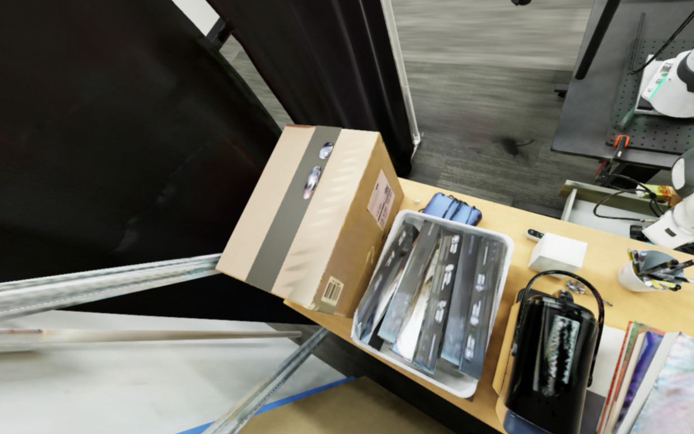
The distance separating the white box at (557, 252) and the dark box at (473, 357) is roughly 279 millimeters.
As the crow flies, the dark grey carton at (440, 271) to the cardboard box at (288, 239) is 328 millimeters.
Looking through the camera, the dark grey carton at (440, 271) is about 609 millimeters away.
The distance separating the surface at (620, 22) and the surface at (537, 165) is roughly 778 millimeters.
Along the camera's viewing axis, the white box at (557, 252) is 577 millimeters out.
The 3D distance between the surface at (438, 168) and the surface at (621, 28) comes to 1039 millimeters.
